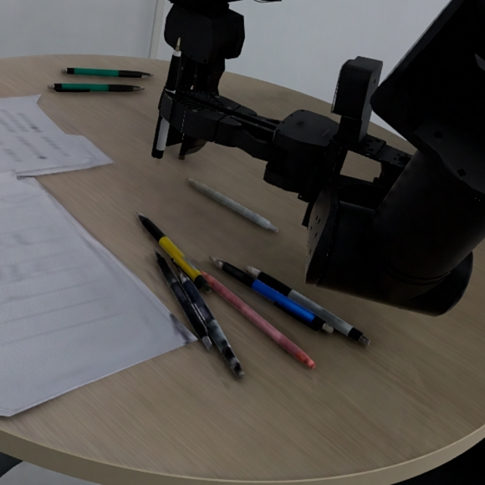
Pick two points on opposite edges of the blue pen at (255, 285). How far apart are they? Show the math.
True span ≈ 14.8 cm
Edges: (209, 257), (331, 332)
Apparent span = sqrt((331 - 209)^2 + (332 - 257)^2) = 143 px
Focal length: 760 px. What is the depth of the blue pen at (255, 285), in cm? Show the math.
Depth = focal length * true span / apparent span = 760 * 14.8 / 143 = 78.7 cm
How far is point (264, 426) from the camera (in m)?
0.612
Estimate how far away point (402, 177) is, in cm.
54.1
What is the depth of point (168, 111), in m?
0.792
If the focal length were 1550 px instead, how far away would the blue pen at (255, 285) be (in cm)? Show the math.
Depth = focal length * true span / apparent span = 1550 * 14.8 / 143 = 160.4 cm
